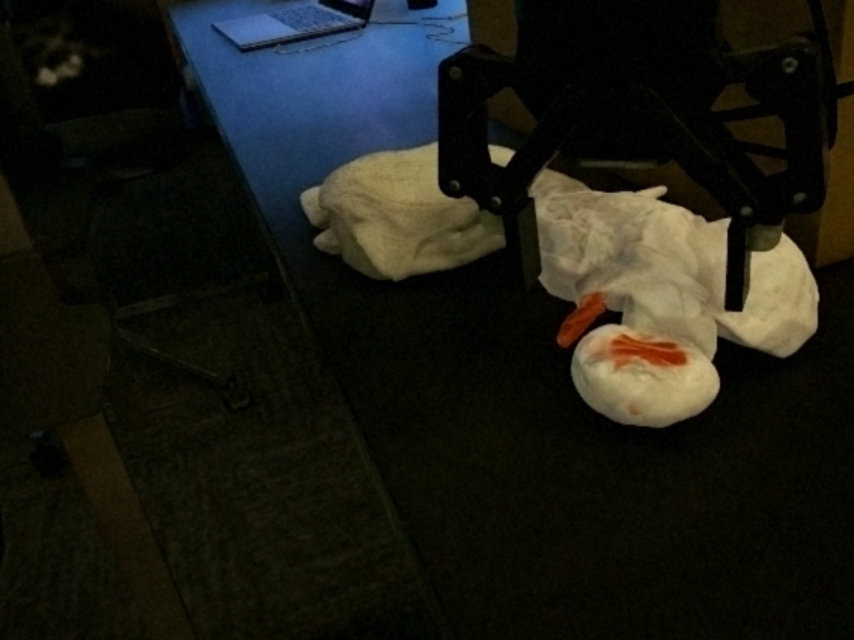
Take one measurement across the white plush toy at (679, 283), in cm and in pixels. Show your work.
Actual size: about 12.0 cm
Endpoints: (566, 318), (798, 248)
Apparent size = sqrt((798 - 566)^2 + (318 - 248)^2) = 242 px
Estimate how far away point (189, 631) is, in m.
0.409
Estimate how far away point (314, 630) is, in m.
1.260
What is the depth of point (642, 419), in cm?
35.1
